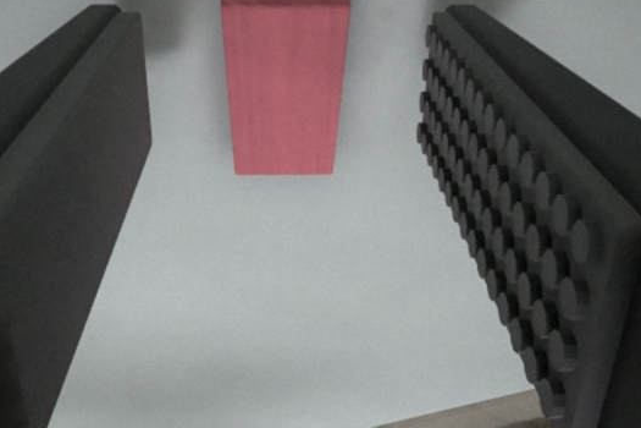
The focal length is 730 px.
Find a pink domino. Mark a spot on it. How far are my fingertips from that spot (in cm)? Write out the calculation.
Where the fingertips would meet: at (283, 79), depth: about 10.8 cm
Pink domino: at (275, 100), depth: about 12.3 cm
Forward = object depth - fingertip depth = 12.3 - 10.8 = 1.5 cm
Right of the fingertips: about -0.2 cm
Down from the fingertips: about 0.1 cm
Straight-line distance = sqrt(forward^2 + right^2 + down^2) = sqrt(1.5^2 + (-0.2)^2 + 0.1^2) = 1.5 cm
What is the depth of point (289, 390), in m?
0.272
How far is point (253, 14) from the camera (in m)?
0.106
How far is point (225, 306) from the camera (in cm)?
20.9
